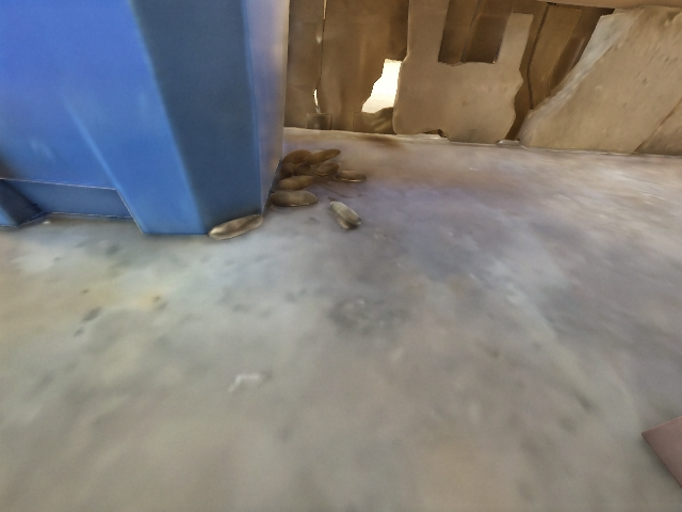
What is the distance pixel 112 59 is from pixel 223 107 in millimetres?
55

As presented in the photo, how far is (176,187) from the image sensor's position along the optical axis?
0.195m

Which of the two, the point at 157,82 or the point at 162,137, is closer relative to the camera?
the point at 157,82

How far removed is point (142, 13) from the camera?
129 mm

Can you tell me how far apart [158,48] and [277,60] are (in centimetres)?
12.9

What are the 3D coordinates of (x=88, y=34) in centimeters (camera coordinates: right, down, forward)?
(-12.3, -10.8, 13.3)

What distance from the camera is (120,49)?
0.137 m

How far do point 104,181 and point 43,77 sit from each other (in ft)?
0.206

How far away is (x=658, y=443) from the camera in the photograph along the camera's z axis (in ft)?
0.417

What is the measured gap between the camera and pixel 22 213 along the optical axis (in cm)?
22.1

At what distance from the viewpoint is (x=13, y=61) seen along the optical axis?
0.140 meters

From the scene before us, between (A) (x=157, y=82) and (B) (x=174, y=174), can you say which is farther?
(B) (x=174, y=174)

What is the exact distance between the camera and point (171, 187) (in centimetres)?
19.4

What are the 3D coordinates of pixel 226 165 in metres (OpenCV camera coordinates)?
(-0.085, -0.067, 0.203)

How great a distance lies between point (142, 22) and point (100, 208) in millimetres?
164

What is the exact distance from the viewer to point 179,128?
0.168m

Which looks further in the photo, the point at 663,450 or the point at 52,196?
the point at 52,196
